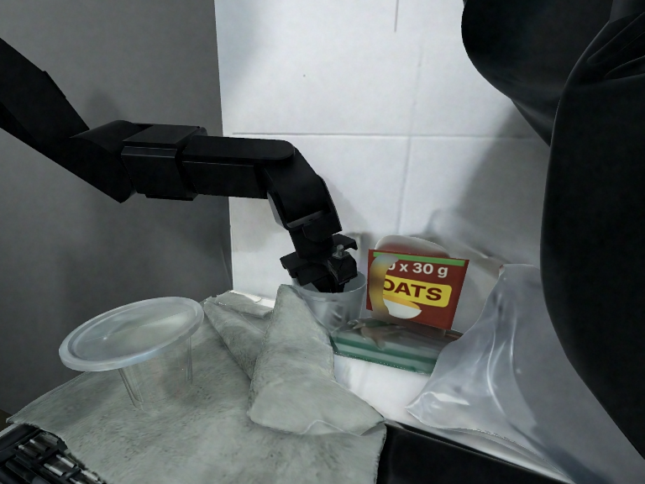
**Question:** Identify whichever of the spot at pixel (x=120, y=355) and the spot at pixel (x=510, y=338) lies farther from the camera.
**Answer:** the spot at pixel (x=510, y=338)

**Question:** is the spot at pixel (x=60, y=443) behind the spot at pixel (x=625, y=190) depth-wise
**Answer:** yes

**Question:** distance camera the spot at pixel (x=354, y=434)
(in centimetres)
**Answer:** 25.6 cm

